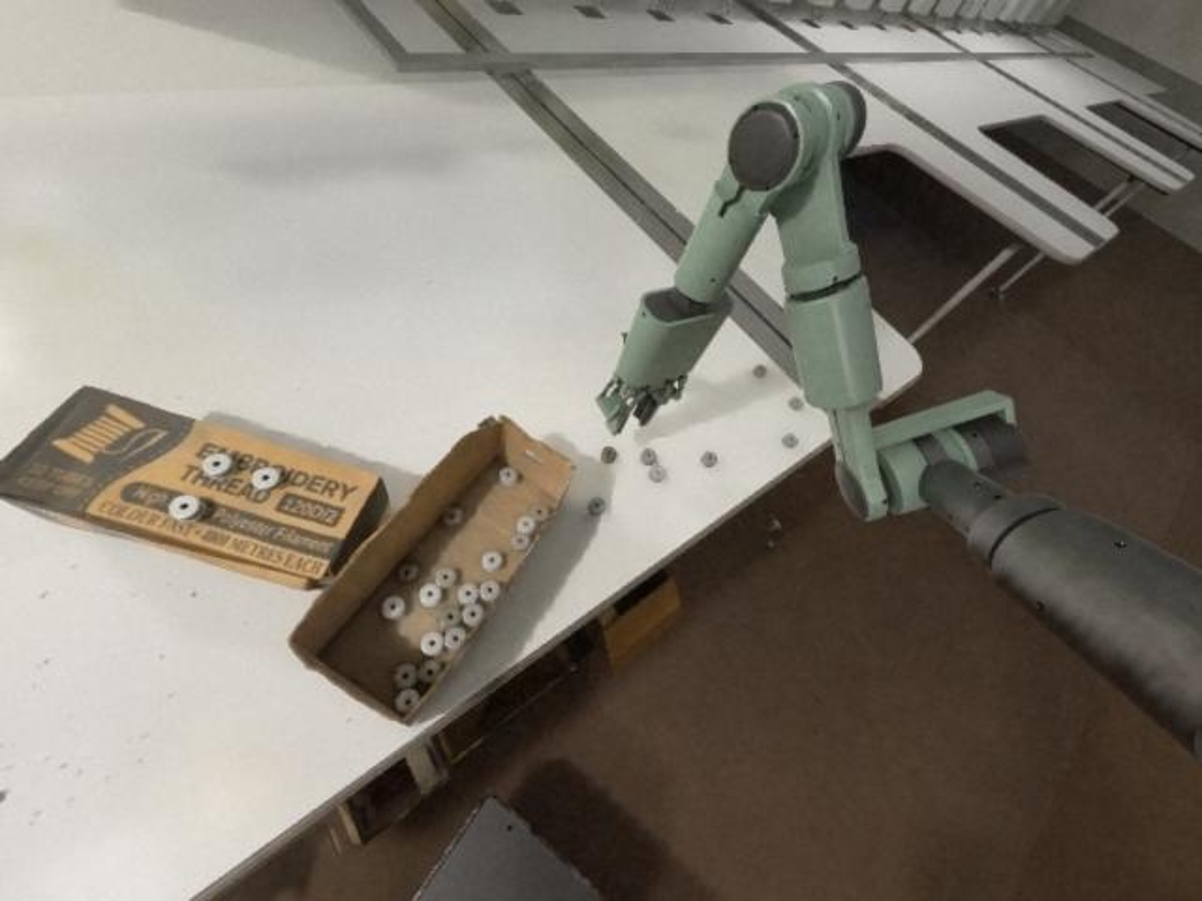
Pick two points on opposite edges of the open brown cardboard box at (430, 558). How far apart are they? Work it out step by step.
Actual span ~ 13.3 cm
Endpoints: (383, 525), (497, 606)
Span in pixels = sqrt((497 - 383)**2 + (606 - 525)**2) = 140 px
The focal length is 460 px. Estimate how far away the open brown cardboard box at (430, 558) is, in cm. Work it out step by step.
Depth = focal length * actual span / span in pixels = 460 * 13.3 / 140 = 43.7 cm
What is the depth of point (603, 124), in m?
1.16
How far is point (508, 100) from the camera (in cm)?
111.2
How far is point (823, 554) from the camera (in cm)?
168.2
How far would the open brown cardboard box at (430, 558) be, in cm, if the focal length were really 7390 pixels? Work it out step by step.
Depth = focal length * actual span / span in pixels = 7390 * 13.3 / 140 = 702.0 cm
